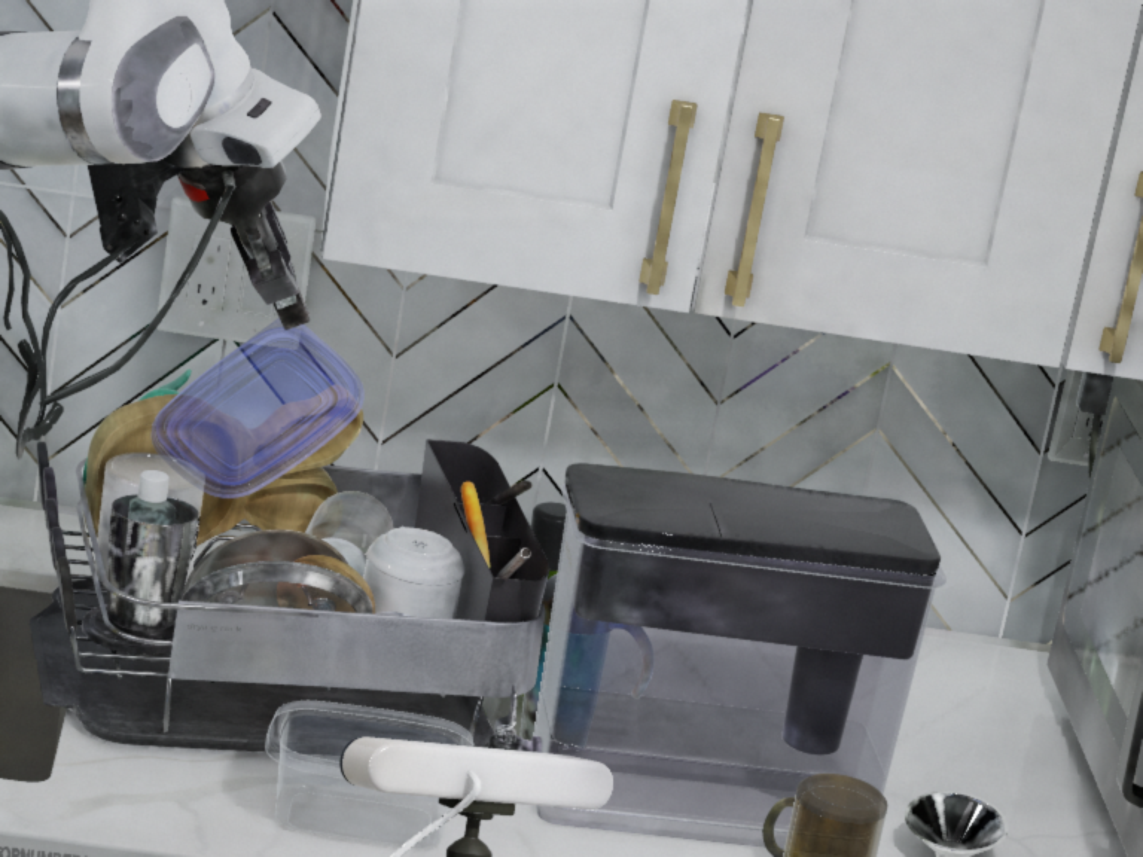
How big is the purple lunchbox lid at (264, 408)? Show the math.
Actual span ≈ 16.3 cm
Endpoints: (178, 473), (337, 353)
Span in pixels = √((337 - 178)² + (473 - 353)²) = 199 px
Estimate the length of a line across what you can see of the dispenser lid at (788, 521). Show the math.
Actual span ≈ 28.5 cm
Endpoints: (568, 498), (931, 537)
Span in pixels = √((931 - 568)² + (537 - 498)²) = 365 px
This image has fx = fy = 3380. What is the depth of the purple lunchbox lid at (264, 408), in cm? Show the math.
Depth = focal length × actual span / span in pixels = 3380 × 16.3 / 199 = 276.9 cm
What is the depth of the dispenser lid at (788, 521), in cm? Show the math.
Depth = focal length × actual span / span in pixels = 3380 × 28.5 / 365 = 263.9 cm
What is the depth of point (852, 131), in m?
2.644
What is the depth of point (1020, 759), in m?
2.899
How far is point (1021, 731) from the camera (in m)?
2.958
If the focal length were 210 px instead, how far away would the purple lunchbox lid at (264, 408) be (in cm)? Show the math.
Depth = focal length × actual span / span in pixels = 210 × 16.3 / 199 = 17.2 cm
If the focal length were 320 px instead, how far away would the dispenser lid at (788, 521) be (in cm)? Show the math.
Depth = focal length × actual span / span in pixels = 320 × 28.5 / 365 = 25.0 cm
